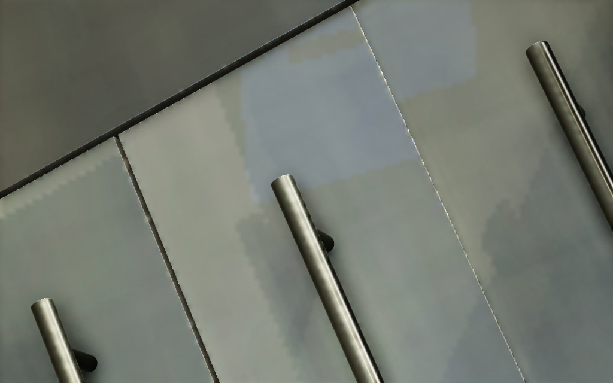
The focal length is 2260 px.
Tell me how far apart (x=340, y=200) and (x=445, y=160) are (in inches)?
2.22

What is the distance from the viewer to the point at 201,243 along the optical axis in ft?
3.777

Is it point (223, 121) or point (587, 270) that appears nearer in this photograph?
point (587, 270)

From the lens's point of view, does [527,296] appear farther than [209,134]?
No

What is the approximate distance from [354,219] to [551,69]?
0.129 metres

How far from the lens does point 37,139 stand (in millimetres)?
1192

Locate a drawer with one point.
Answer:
(373,268)

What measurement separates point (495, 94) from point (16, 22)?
0.270m

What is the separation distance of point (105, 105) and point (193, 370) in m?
0.151

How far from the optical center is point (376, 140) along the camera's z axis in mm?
1130

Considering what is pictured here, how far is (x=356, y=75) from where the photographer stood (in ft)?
3.747

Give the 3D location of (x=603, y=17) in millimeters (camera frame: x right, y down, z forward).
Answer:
(145, -85, 1105)

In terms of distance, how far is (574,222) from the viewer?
42.81 inches

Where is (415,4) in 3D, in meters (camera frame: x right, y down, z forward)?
(0.055, -0.094, 1.141)

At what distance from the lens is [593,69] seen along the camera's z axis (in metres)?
1.101

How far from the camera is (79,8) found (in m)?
1.201

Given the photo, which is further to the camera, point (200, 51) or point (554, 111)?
point (200, 51)

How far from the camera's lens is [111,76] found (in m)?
1.185
